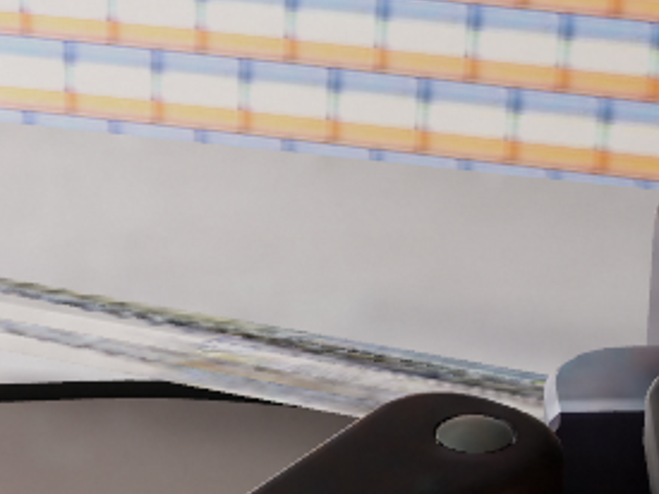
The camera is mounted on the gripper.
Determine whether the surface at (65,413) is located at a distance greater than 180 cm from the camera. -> No
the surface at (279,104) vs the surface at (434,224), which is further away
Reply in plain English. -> The surface at (434,224) is further away.
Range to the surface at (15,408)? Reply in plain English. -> 109.3 cm from the camera.
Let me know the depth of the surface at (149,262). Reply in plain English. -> I'd say 114.1 cm.
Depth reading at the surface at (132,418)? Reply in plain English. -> Roughly 108.5 cm.
